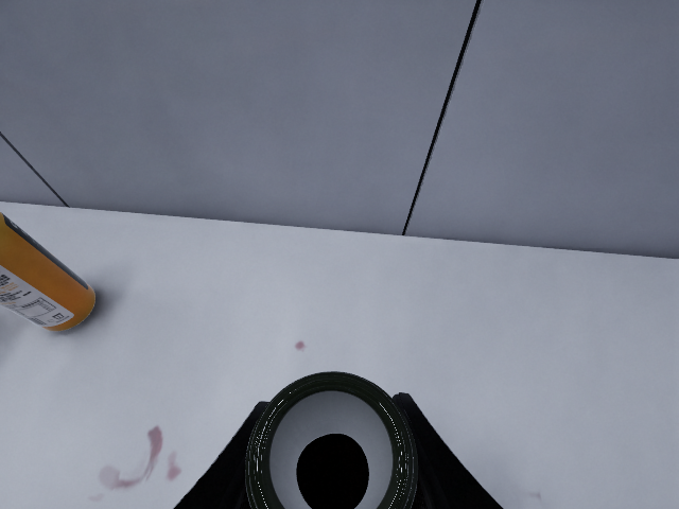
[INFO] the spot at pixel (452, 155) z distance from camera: 312 mm
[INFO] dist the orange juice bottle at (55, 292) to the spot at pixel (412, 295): 322 mm
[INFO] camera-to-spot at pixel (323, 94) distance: 275 mm
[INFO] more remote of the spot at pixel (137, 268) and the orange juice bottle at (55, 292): The spot at pixel (137, 268)
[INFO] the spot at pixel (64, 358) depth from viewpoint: 328 mm
